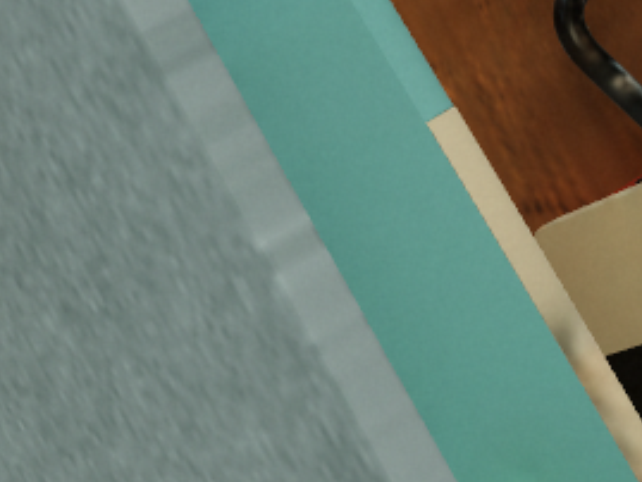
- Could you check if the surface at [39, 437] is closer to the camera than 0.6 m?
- yes
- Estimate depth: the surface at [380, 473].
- approximately 0.271 m
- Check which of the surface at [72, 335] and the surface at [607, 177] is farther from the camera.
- the surface at [607, 177]
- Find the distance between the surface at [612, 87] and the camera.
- approximately 0.596 m
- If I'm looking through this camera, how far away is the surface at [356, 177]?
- approximately 0.431 m
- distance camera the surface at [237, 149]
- approximately 0.271 m
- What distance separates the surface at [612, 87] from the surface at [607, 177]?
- approximately 0.049 m
